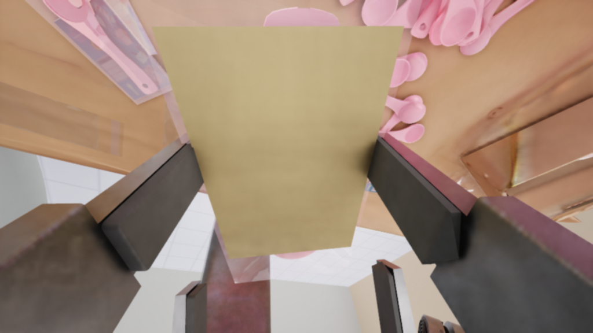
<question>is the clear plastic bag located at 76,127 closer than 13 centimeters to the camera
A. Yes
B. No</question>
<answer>B</answer>
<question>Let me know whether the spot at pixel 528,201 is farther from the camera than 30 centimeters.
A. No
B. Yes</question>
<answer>B</answer>
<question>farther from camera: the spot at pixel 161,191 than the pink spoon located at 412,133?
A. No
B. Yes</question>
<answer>A</answer>
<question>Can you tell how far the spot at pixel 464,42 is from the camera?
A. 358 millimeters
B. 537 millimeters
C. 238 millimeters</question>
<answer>C</answer>
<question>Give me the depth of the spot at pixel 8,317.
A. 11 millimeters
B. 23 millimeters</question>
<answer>B</answer>
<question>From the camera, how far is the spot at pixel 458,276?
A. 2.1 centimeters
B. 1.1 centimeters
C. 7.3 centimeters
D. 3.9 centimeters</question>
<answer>D</answer>
